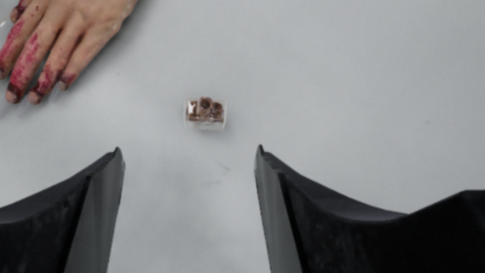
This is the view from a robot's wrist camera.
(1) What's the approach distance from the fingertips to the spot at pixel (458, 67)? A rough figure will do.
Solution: about 15 cm
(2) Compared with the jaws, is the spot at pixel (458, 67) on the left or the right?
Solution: right
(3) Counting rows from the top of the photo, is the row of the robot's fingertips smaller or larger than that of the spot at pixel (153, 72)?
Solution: larger
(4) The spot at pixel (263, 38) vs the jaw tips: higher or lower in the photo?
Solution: higher
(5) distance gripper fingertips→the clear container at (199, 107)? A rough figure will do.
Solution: about 11 cm
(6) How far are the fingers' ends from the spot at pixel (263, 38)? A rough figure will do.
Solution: about 21 cm
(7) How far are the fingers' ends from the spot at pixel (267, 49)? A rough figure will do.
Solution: about 20 cm
